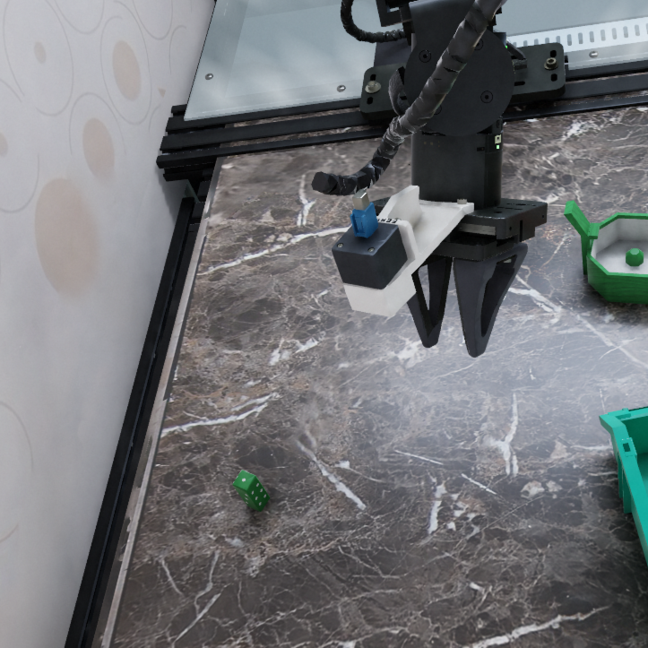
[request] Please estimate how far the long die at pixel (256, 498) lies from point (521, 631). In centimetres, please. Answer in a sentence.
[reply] Measured in 3D, the distance from the long die at pixel (256, 498) to point (521, 631) is 21.5 centimeters.
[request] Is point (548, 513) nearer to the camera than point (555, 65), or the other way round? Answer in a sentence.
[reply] Out of point (555, 65) and point (548, 513), closest to the camera is point (548, 513).
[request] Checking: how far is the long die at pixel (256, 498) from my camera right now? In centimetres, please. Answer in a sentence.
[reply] The long die at pixel (256, 498) appears at a camera distance of 71.0 centimeters.
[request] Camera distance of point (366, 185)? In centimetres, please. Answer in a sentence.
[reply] The z-distance from the camera to point (366, 185) is 53.4 centimeters.
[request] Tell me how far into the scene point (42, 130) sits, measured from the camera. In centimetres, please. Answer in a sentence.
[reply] The depth of point (42, 130) is 80.8 centimeters.
